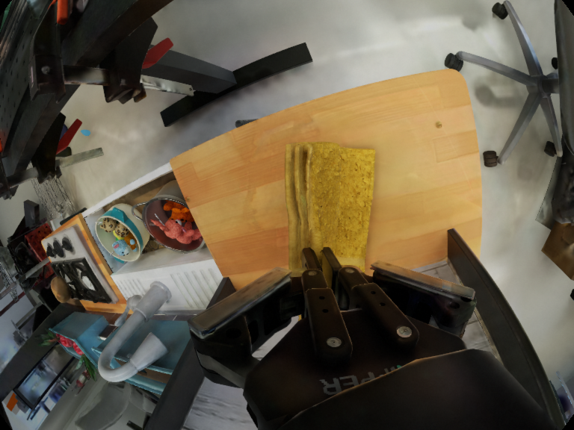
What's the depth to the blue orange plushie at pixel [119, 247]? Answer: 42.3 centimeters
What's the depth to the pink plushie at pixel [171, 225]? Answer: 38.4 centimeters
What's the depth to the spot at [423, 311]? Answer: 10.5 centimeters
What's the depth to the kitchen tap at pixel [140, 357]? Answer: 23.9 centimeters
